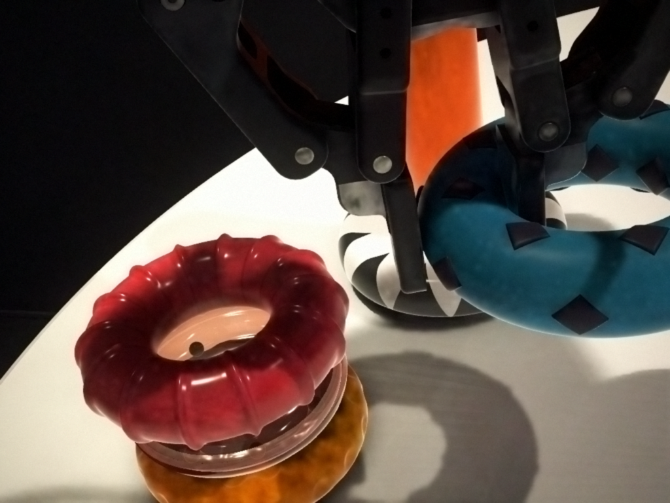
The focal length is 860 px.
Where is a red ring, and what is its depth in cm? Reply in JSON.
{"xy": [122, 313], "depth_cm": 29.7}
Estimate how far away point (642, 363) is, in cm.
33.4
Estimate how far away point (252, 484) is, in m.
0.290
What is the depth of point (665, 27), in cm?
19.5
